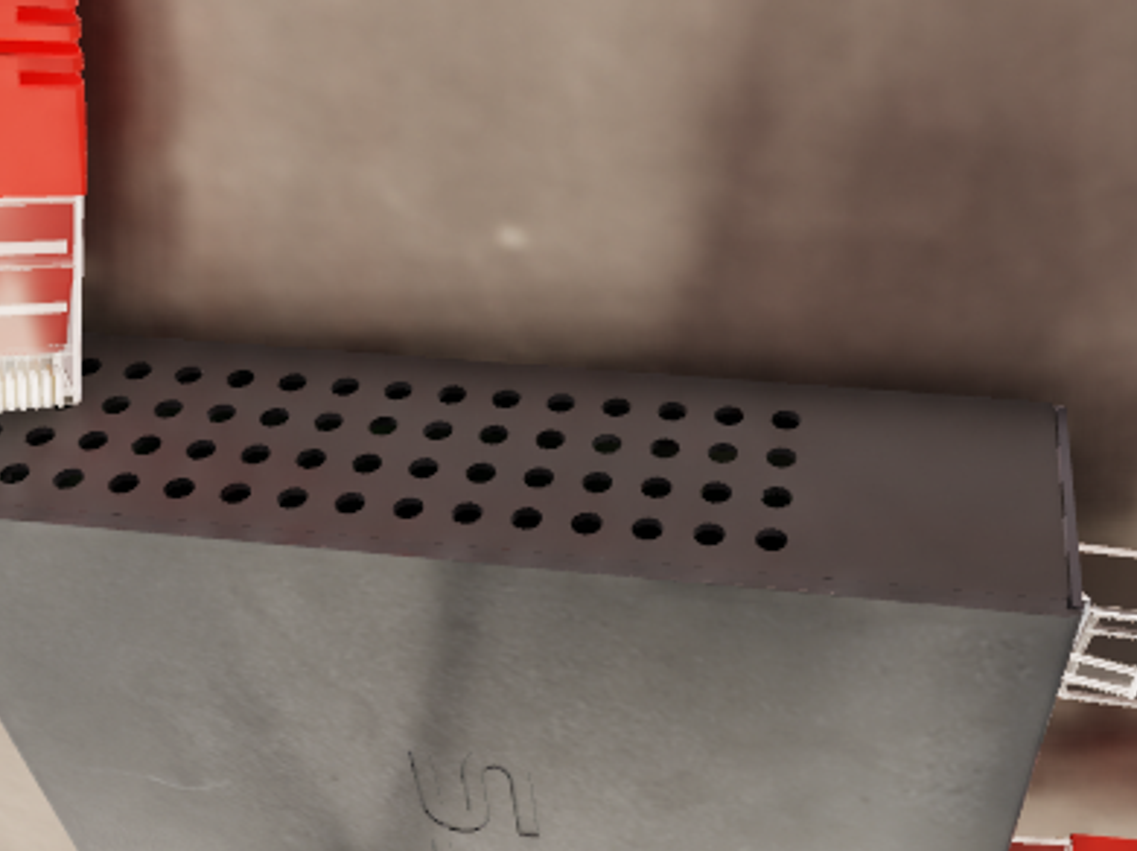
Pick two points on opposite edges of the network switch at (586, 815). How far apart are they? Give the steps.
Physical size ≈ 9.9 cm
Edge pixels: (32, 775), (1011, 846)
Size in the image = √((1011 - 32)² + (846 - 775)²) = 982 px
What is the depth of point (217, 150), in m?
0.12
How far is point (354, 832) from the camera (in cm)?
14.2
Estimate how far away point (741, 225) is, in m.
0.11
